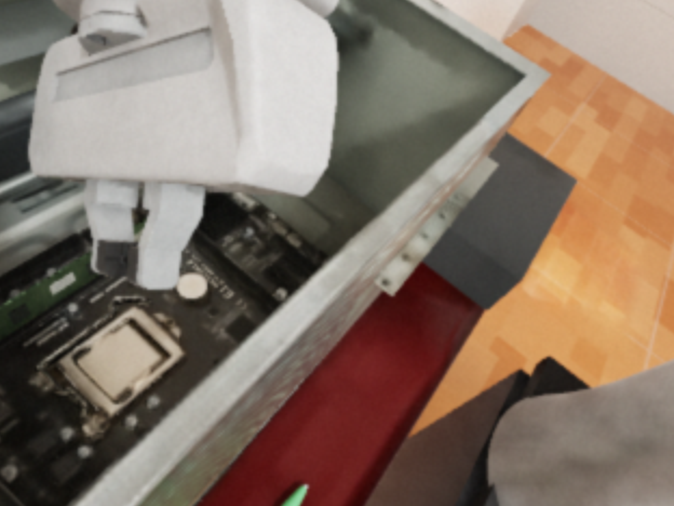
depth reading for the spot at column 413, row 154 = 346 mm
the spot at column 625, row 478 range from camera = 222 mm
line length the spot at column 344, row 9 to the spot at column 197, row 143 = 210 mm
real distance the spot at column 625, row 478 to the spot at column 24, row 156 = 447 mm
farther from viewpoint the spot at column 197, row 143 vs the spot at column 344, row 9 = the spot at column 344, row 9
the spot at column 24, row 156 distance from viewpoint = 349 mm
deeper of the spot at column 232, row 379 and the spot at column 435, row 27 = the spot at column 435, row 27
